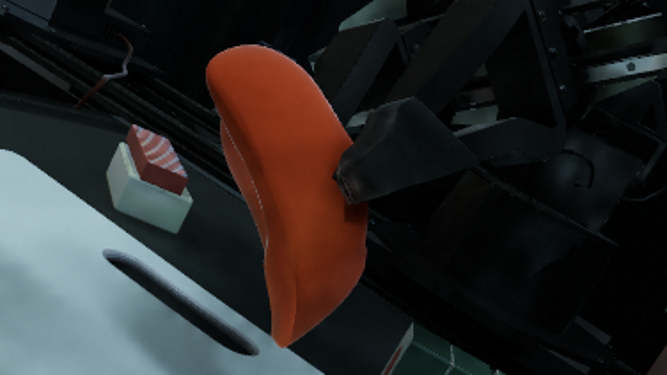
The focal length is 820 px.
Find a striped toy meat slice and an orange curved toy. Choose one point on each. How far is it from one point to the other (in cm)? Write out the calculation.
Striped toy meat slice: at (171, 175), depth ~ 44.1 cm
Orange curved toy: at (302, 130), depth ~ 22.3 cm
Offset in the image plane ~ 7.2 cm
Depth offset = 44.1 - 22.3 = 21.8 cm
Total distance = sqrt(offset in the image plane**2 + depth offset**2) = sqrt(7.2**2 + 21.8**2) = 23.0 cm
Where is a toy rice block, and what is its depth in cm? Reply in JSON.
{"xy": [151, 208], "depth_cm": 44.7}
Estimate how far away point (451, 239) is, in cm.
59.2
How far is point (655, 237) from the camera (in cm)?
74.3
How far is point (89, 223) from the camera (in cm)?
38.4
